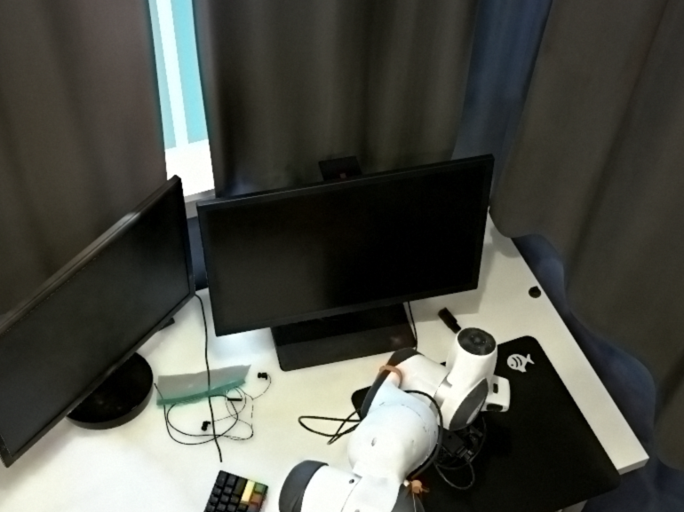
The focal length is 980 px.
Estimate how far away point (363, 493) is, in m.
1.371
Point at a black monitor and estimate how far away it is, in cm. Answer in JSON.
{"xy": [103, 377], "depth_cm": 197.6}
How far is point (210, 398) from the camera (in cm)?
208.2
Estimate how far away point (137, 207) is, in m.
1.786
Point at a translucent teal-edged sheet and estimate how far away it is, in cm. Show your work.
Location: (192, 384)
Opposite edges: (157, 391), (244, 380)
Apparent span = sqrt((244 - 157)^2 + (391 - 380)^2) = 88 px
True span: about 18.5 cm
Distance from the camera = focal length * true span / apparent span = 980 * 18.5 / 88 = 206.0 cm
